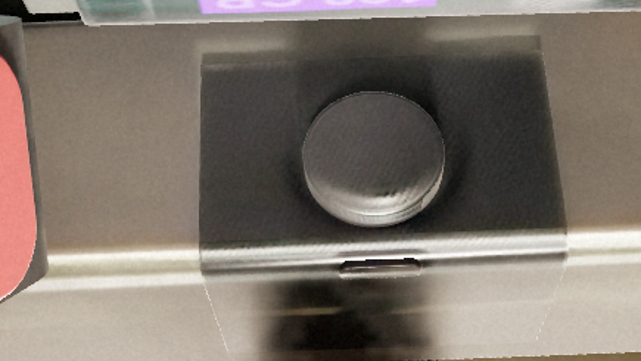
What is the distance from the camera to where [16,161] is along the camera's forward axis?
0.148 metres

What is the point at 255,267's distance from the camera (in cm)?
20.6

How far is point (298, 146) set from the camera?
21.5 centimetres

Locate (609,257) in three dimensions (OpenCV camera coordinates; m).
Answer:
(0.056, 0.015, 0.208)

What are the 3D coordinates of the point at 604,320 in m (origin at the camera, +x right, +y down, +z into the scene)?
(0.062, 0.031, 0.236)

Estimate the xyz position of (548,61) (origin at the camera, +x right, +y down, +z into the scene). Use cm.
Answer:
(4.7, -2.5, 22.3)

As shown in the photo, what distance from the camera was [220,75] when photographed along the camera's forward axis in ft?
0.730

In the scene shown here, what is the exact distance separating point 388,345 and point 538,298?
40mm

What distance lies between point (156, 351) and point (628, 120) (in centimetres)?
11.5

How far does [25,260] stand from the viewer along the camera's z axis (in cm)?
15.1

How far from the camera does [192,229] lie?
0.208m

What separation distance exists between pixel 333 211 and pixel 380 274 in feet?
0.051

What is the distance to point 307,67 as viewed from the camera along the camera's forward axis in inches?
8.77

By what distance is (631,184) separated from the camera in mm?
210

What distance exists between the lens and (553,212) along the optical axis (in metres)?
0.207

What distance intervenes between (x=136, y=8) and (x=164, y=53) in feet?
0.258
